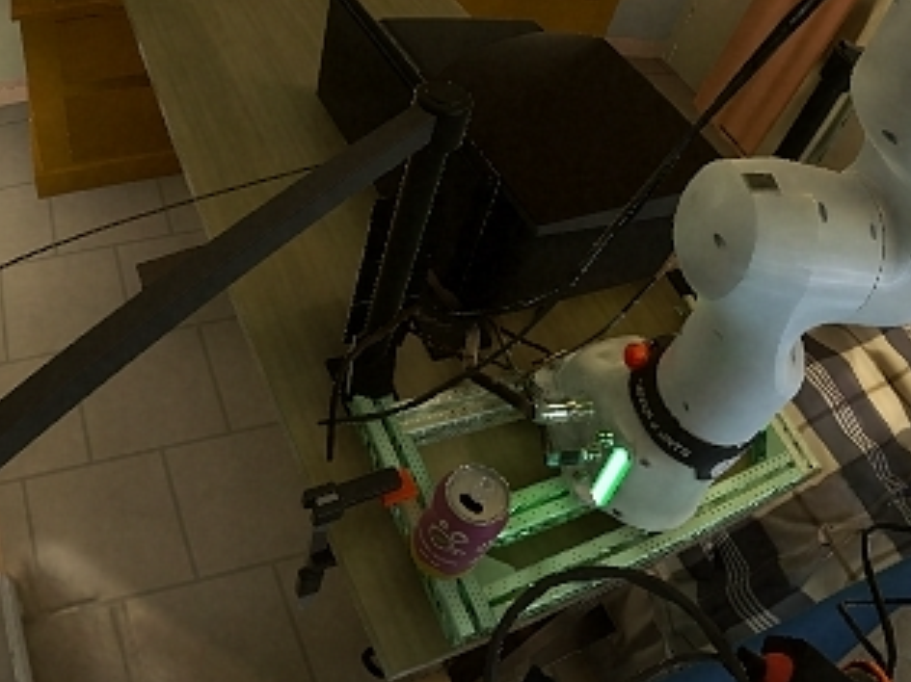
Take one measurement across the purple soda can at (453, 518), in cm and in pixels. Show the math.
Actual span ≈ 5.8 cm
Endpoints: (428, 504), (493, 540)
Span in pixels = sqrt((493 - 428)^2 + (540 - 504)^2) = 74 px
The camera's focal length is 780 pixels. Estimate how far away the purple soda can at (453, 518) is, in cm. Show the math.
Depth = focal length * actual span / span in pixels = 780 * 5.8 / 74 = 61.1 cm
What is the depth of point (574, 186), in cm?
76.7
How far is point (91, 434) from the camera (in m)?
1.610
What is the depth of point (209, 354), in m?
1.780
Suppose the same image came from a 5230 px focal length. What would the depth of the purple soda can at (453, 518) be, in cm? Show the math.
Depth = focal length * actual span / span in pixels = 5230 * 5.8 / 74 = 409.9 cm
